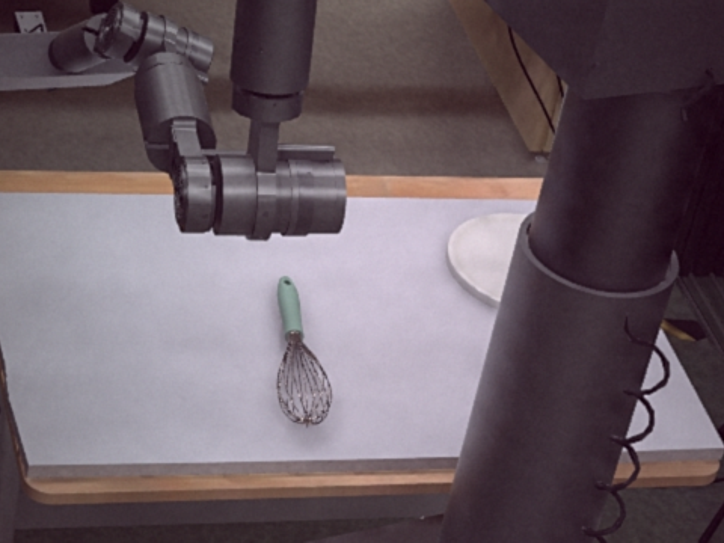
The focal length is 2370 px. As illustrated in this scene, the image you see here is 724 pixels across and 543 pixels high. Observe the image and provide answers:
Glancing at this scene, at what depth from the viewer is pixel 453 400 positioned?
2.668 metres

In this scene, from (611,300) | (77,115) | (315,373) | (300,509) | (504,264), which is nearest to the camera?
(611,300)

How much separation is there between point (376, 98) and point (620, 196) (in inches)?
92.08

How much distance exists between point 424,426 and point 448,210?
450mm

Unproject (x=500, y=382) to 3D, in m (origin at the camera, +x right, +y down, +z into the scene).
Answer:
(0.134, 0.108, 2.304)

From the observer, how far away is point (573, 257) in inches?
86.49

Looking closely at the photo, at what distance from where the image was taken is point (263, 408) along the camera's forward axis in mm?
2595

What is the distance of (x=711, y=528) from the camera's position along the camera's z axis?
3.554m

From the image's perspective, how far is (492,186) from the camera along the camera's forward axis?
3093mm

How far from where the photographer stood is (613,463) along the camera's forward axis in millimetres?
2354

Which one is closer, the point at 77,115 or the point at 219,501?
the point at 219,501

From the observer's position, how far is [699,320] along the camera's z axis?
4.038 m

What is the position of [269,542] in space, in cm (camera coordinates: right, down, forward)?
(-13.2, 38.6, 338.1)

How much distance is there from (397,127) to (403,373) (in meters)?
1.742

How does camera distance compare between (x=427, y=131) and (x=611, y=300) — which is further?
(x=427, y=131)

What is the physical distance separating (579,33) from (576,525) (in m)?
0.592

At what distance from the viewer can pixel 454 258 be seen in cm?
288.1
